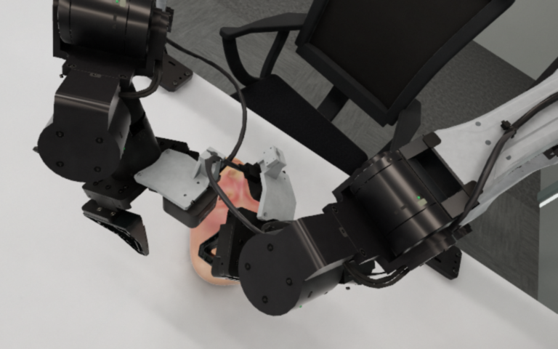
Calculate the distance from the spot at (314, 105) to the spot at (240, 295). Give it in centimeters. Digits only.
Answer:
164.6
Depth to the spot at (115, 24), please. Give it in centimeters. Digits only.
Answer:
30.6
From where this photo was taken, how far away is the spot at (222, 145)? Give it in centimeters. Digits only.
Answer:
70.3
